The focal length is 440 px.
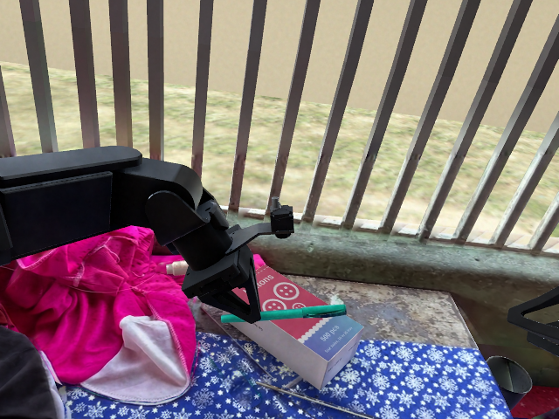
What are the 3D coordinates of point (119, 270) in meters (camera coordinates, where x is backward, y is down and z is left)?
(-0.639, 0.088, 0.231)

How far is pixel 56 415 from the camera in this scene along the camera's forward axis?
0.481 meters

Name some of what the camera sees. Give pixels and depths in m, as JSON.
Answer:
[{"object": "green pen", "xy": [279, 313], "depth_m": 0.535}, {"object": "thin metal rod", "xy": [329, 405], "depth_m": 0.558}]

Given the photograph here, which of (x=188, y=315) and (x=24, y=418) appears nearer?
(x=24, y=418)

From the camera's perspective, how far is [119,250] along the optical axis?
658mm

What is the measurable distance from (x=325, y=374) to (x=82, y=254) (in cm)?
37.1

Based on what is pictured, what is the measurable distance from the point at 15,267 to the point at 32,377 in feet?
0.532

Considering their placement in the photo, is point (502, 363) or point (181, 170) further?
point (502, 363)

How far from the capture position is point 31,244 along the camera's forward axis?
379mm

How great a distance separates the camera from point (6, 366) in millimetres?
489

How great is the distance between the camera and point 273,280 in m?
0.666

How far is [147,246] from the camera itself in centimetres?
70.6

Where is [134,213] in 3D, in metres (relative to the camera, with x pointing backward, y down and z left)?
(-0.452, 0.004, 0.147)

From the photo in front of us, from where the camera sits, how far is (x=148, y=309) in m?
0.626

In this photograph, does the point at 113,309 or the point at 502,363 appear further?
the point at 502,363

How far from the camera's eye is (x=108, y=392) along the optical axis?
1.746ft

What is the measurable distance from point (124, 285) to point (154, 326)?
87mm

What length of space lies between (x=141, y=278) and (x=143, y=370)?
0.158 meters
